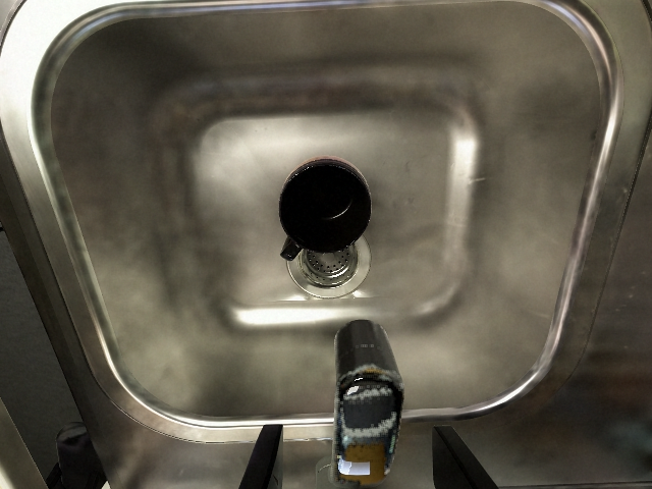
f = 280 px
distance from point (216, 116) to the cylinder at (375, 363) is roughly thirty-three centimetres
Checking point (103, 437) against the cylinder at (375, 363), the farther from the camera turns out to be point (103, 437).
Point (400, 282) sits forty centimetres from the camera.
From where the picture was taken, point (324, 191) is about thirty-five centimetres away.
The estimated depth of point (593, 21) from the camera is eighteen centimetres.
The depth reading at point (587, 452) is thirty centimetres.
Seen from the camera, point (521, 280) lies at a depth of twenty-nine centimetres.
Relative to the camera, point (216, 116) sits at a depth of thirty-two centimetres.
